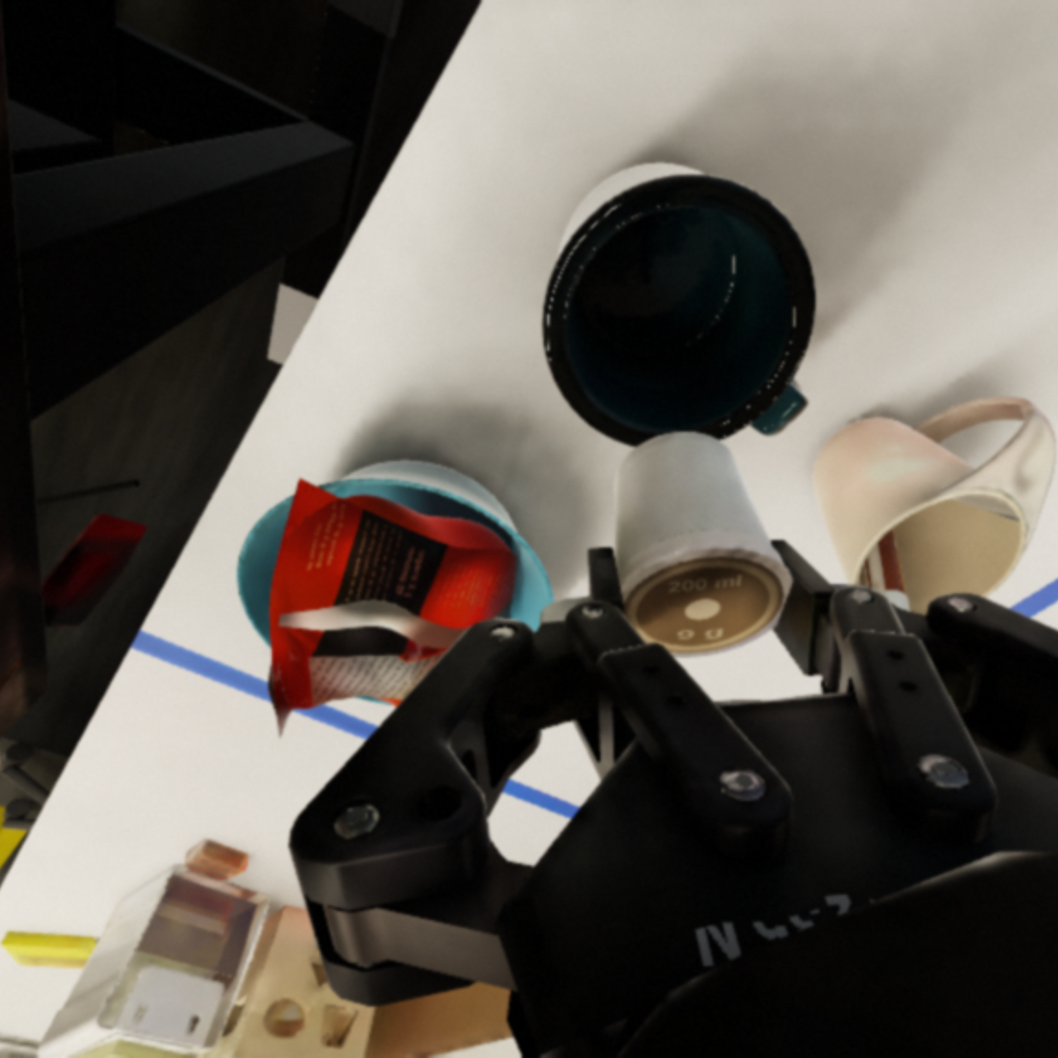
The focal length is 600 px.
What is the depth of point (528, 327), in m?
0.316
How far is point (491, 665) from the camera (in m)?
0.108
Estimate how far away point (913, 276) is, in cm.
30.9
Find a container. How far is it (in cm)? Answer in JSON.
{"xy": [162, 974], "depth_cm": 57.7}
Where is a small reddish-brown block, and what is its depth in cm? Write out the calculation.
Position in the image: (202, 860)
Opposite edges: (189, 850), (244, 870)
Span in pixels = √((244 − 189)² + (870 − 850)²) = 59 px
True span ≈ 5.8 cm
Depth = focal length × true span / span in pixels = 600 × 5.8 / 59 = 59.0 cm
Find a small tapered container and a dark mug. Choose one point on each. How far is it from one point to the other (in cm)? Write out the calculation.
Small tapered container: at (695, 537), depth ≈ 14.0 cm
Dark mug: at (664, 326), depth ≈ 30.5 cm
Difference across the image ≈ 10.6 cm
Depth difference = 30.5 − 14.0 = 16.5 cm
Straight-line distance = √(difference across the image² + depth difference²) = √(10.6² + 16.5²) = 19.6 cm
